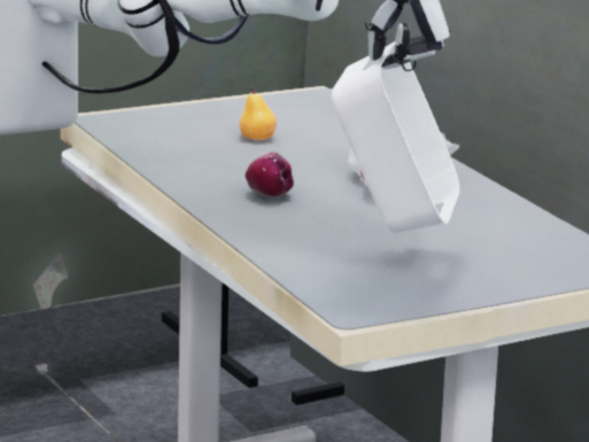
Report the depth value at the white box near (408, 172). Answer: About 3.30 m.
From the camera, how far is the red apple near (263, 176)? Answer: About 3.68 m.
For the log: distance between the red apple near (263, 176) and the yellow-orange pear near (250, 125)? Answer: About 0.35 m.
